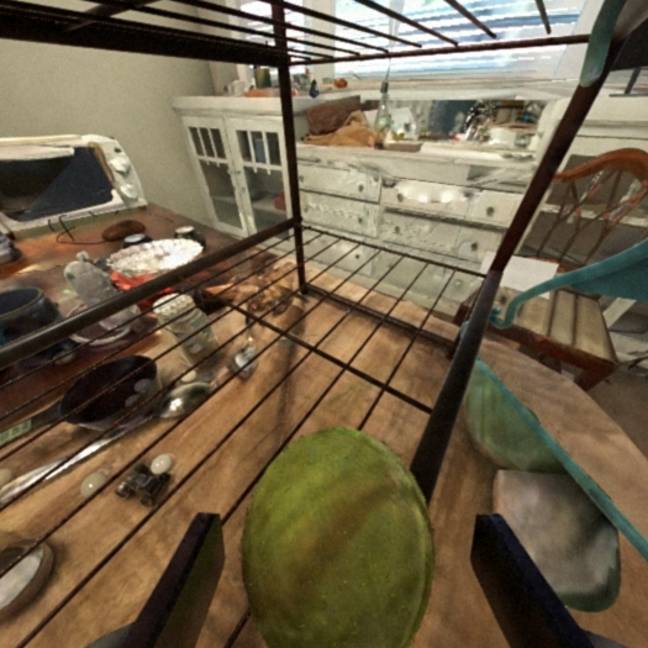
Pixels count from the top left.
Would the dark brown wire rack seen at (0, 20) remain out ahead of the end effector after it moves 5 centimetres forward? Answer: yes
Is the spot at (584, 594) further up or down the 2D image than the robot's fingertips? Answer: down
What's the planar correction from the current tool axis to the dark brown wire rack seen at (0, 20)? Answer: 18 centimetres to the left and 22 centimetres up
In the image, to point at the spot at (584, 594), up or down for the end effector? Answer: down
